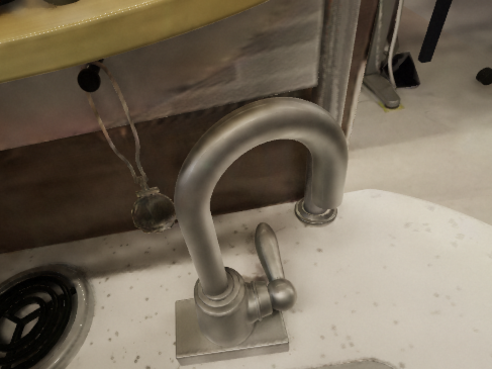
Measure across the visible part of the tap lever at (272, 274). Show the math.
Physical size ≈ 7.4 cm
Endpoints: (260, 222), (281, 311)
Size in the image = √((281 − 260)² + (311 − 222)²) = 91 px
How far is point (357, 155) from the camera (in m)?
1.22
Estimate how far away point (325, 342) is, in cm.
25.0
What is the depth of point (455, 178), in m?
1.06
